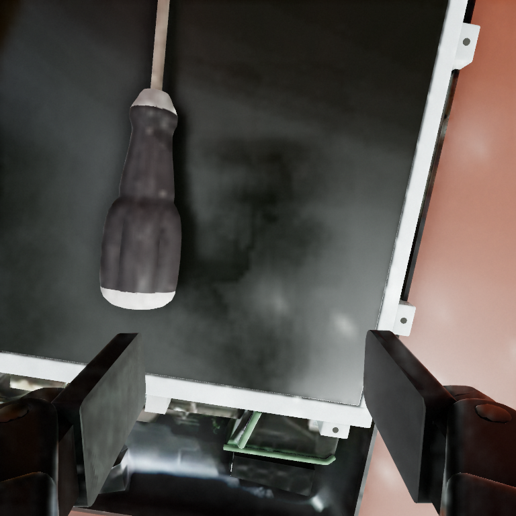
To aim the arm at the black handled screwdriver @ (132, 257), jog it 2 inches left and 1 inch up.
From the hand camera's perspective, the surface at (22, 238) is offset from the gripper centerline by 1 inch up.
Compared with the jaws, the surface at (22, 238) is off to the left.
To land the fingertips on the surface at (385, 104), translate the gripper 2 inches right, 3 inches up and 3 inches forward.
